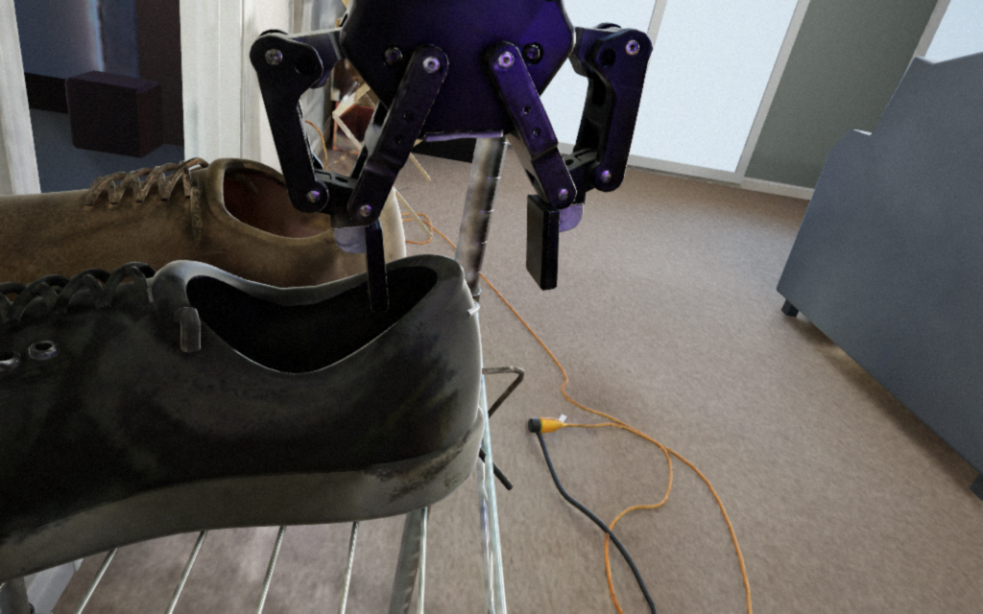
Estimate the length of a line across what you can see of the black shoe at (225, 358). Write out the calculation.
True span ~ 11.0 cm
Endpoints: (211, 265), (252, 526)
Span in the image = sqrt((252 - 211)**2 + (526 - 265)**2) = 264 px
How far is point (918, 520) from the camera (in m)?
1.29
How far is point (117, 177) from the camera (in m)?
0.35
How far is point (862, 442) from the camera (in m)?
1.52
